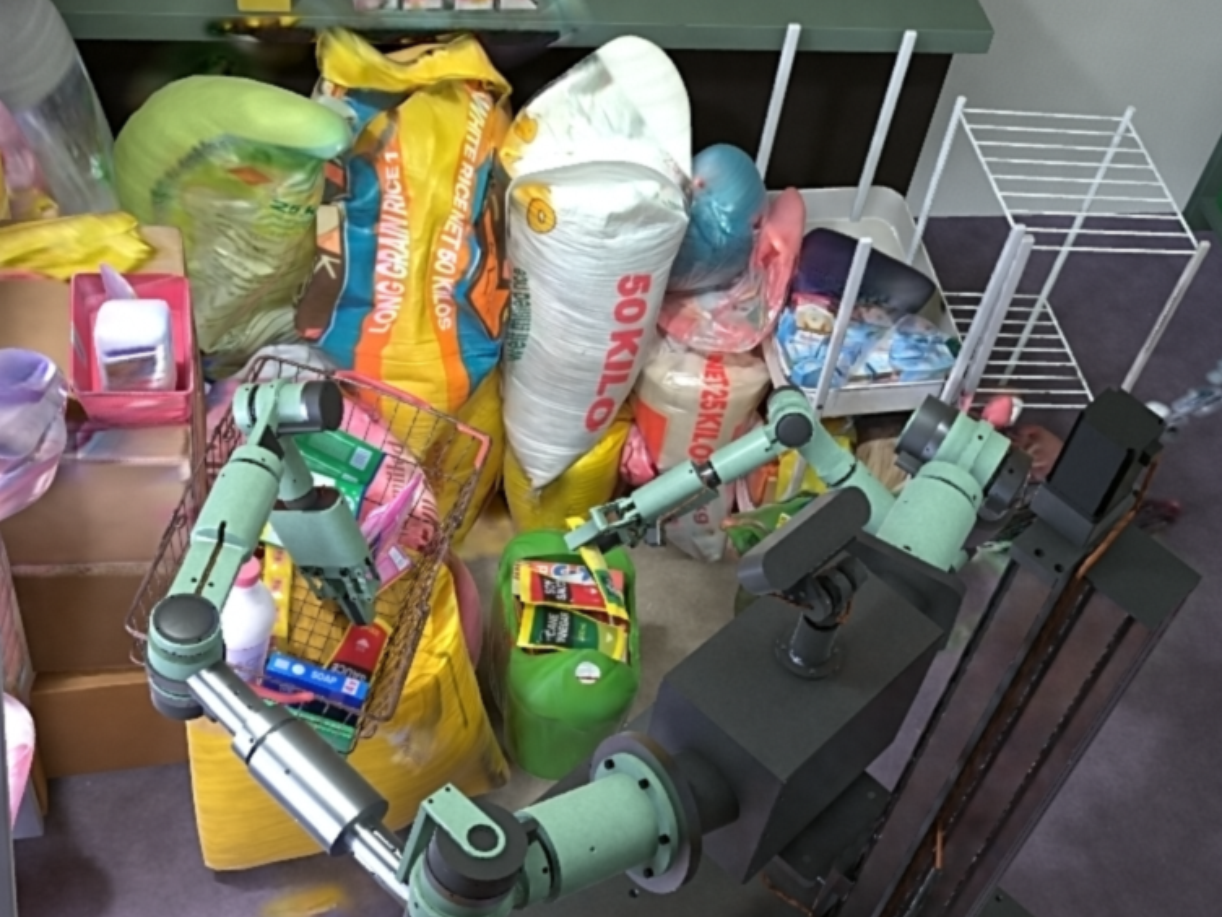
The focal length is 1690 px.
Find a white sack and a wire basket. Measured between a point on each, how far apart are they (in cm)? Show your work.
White sack: at (571, 234), depth ≈ 230.0 cm
Wire basket: at (485, 454), depth ≈ 216.3 cm
Offset across the image ≈ 32.4 cm
Depth offset = 230.0 - 216.3 = 13.7 cm
Distance = sqrt(offset across the image^2 + depth offset^2) = sqrt(32.4^2 + 13.7^2) = 35.2 cm
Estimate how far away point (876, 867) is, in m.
1.751
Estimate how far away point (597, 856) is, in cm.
161.0
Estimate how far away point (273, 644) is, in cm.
211.1
